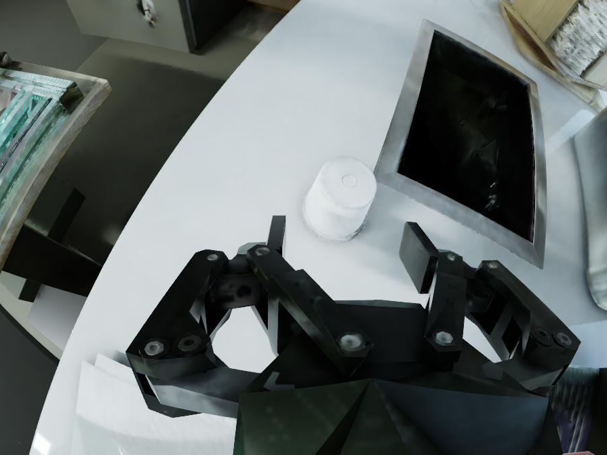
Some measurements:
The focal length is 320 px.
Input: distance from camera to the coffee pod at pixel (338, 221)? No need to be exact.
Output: Around 8 inches.
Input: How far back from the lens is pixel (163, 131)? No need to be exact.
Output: Around 49 inches.
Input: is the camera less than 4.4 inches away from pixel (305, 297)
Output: Yes.
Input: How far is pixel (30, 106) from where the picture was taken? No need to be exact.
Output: Around 13 inches.
